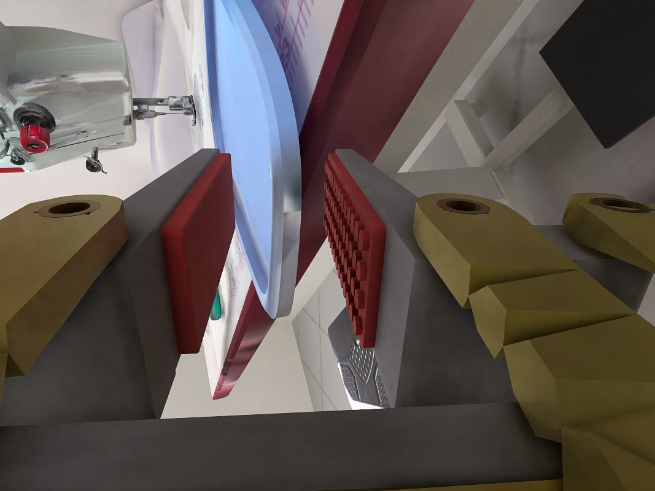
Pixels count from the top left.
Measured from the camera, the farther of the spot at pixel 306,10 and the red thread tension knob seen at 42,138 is the red thread tension knob seen at 42,138.
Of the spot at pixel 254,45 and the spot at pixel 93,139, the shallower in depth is the spot at pixel 254,45.
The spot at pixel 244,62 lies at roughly 137 millimeters from the camera.
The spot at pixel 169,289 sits 55 millimeters from the camera.
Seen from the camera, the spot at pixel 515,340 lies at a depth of 26 millimeters.
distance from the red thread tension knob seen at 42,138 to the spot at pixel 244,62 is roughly 213 millimeters
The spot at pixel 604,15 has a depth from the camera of 640 millimeters.
